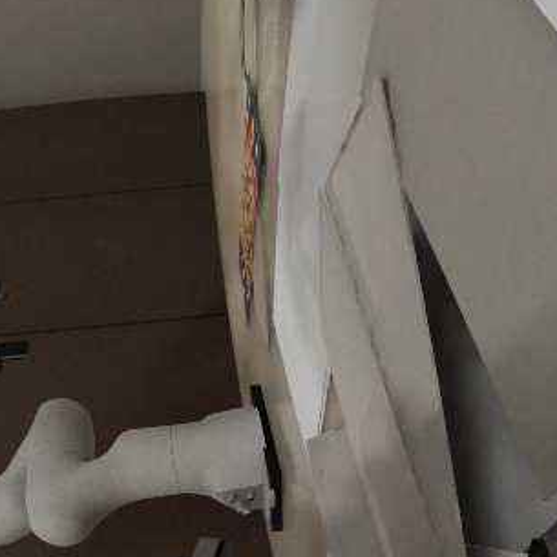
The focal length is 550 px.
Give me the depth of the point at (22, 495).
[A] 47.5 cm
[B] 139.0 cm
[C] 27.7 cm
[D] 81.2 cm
[D] 81.2 cm
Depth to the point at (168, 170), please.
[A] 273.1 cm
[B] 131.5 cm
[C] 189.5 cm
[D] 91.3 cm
[C] 189.5 cm
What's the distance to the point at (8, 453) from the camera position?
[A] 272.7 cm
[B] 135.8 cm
[B] 135.8 cm
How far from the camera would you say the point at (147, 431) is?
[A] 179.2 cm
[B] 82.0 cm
[B] 82.0 cm
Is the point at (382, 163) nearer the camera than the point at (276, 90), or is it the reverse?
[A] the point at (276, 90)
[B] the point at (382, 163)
[B] the point at (382, 163)
